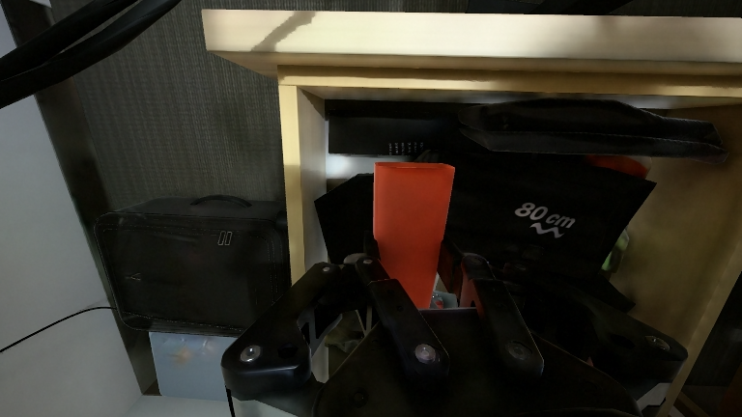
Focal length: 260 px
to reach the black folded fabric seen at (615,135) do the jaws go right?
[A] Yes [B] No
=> [A]
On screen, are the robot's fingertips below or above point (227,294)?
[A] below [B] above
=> [B]
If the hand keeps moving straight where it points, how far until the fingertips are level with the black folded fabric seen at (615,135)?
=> 1.8 centimeters
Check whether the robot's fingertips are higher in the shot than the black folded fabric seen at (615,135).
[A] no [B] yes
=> [A]
